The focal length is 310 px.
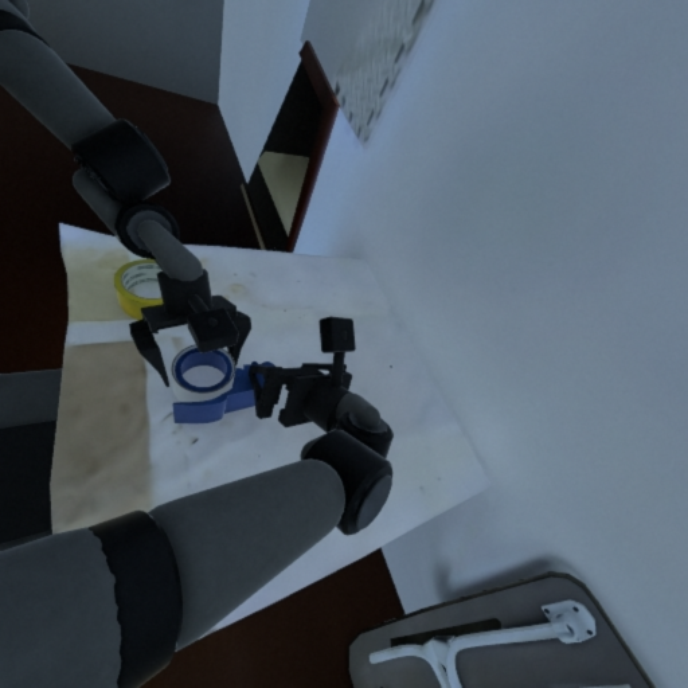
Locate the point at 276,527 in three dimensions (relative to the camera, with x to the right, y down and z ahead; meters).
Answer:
(-0.037, 0.099, 0.169)

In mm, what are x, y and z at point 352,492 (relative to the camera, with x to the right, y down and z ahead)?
(6, 106, 224)

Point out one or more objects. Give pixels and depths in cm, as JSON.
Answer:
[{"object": "blue tape dispenser", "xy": [237, 402], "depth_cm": 43.8}]

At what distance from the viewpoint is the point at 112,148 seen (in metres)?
0.284

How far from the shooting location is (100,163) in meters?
0.281

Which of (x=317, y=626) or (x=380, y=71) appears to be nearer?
(x=380, y=71)

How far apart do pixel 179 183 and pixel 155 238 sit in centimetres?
150.5

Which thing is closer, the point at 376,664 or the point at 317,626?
the point at 376,664

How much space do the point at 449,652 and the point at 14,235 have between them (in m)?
1.628

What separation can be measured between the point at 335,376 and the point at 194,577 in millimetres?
259

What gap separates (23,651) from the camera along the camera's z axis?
0.298ft

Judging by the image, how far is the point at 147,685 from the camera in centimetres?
59.5

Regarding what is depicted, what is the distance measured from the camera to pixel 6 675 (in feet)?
0.285

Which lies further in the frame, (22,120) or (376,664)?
(22,120)

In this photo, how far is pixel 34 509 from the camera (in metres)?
0.526

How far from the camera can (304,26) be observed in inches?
38.47

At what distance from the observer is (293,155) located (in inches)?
44.45

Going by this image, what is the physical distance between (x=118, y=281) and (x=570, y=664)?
0.828 meters
